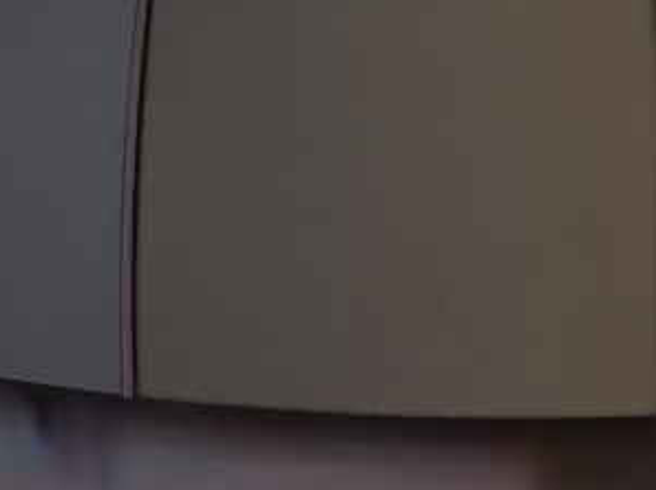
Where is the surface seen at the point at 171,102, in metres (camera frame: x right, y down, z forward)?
(-0.028, -0.025, 0.123)

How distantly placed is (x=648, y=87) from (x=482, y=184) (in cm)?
3.2

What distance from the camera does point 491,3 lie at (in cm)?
11.1

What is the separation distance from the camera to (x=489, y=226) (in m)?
0.11

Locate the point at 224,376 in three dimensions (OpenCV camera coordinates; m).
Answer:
(-0.018, 0.022, 0.121)

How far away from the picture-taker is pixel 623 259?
0.11 m

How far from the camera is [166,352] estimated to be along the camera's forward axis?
0.403 feet

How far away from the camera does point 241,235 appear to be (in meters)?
0.12

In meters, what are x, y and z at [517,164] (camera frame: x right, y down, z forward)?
(0.030, -0.013, 0.110)

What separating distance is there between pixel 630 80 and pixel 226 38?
2.73 inches

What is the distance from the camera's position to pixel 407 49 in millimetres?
114

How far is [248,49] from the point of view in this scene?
0.394 ft

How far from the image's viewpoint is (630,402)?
0.347 ft

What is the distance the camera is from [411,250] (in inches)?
4.48
